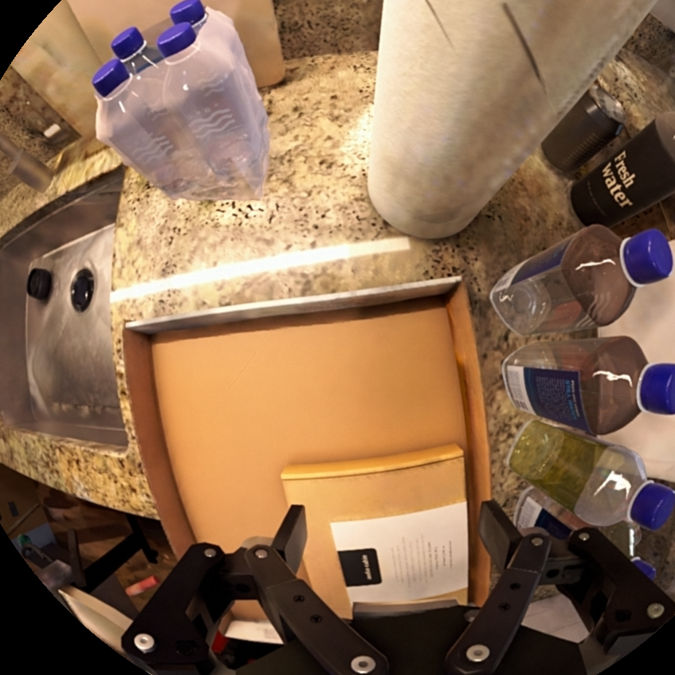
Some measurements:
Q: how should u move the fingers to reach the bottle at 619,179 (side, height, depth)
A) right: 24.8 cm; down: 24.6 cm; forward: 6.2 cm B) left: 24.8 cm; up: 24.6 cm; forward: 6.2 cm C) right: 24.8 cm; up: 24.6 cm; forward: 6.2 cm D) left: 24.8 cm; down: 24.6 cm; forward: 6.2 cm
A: C
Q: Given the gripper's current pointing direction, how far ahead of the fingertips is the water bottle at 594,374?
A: 1.0 cm.
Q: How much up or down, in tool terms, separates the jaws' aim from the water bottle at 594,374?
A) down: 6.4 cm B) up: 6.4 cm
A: B
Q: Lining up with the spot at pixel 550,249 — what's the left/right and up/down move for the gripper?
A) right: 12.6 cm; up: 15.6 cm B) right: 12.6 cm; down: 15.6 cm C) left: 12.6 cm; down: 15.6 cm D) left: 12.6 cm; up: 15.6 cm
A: A
